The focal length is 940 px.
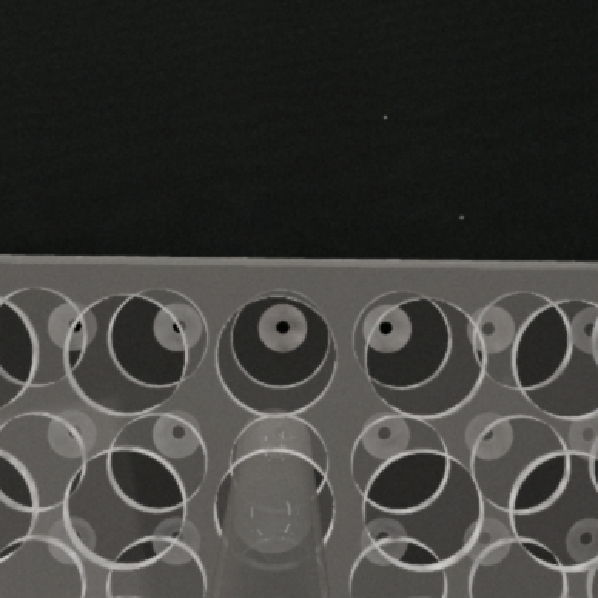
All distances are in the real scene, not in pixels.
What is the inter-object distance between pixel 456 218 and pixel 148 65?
0.265ft

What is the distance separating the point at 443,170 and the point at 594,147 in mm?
36

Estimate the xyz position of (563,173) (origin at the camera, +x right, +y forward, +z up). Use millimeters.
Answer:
(63, 222, 30)

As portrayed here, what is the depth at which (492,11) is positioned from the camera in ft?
0.72

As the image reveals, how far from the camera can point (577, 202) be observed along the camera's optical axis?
8.75 inches

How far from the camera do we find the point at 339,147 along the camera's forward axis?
0.727ft

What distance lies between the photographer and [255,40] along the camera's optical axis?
22.0 centimetres

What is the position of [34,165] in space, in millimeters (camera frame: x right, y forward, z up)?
(-62, 221, 31)

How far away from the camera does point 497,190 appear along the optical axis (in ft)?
0.73

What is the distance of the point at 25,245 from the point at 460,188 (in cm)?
10.3

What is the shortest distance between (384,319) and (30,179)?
0.09 m

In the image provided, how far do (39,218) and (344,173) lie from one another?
0.238 feet

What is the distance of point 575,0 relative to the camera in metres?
0.22

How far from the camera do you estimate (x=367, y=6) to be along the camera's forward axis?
0.22m

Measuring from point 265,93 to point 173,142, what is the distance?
0.97 inches

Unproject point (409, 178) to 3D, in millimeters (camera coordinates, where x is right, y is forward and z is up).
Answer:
(26, 222, 29)

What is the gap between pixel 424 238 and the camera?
0.22 meters

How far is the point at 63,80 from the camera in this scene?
0.22m
